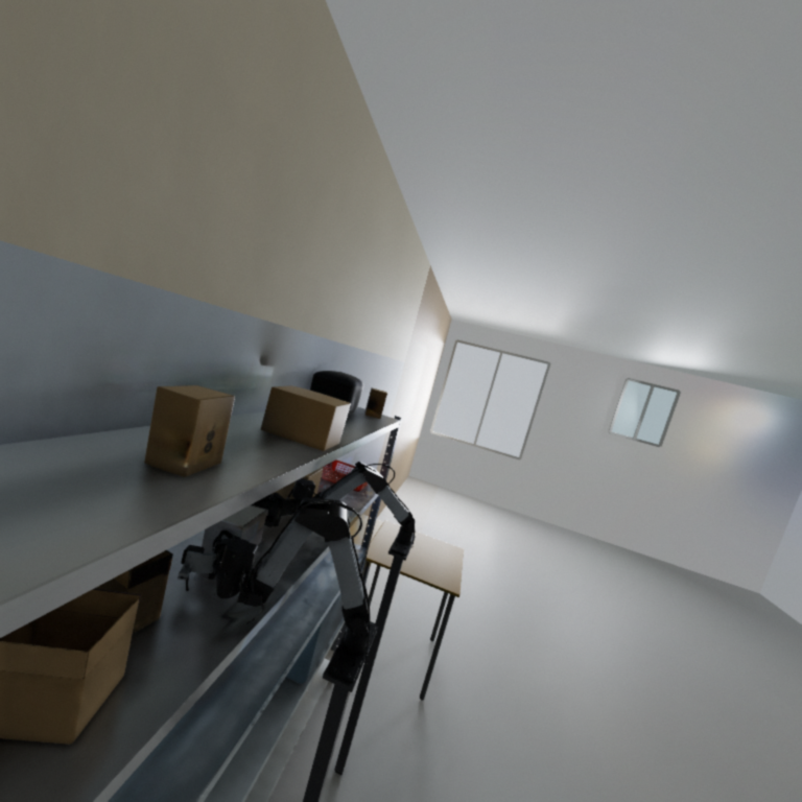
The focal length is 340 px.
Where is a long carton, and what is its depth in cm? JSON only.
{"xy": [312, 425], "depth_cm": 99.8}
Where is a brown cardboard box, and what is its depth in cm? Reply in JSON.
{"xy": [189, 424], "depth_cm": 61.1}
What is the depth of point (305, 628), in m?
1.351
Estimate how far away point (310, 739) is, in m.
1.738
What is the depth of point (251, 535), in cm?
103.6
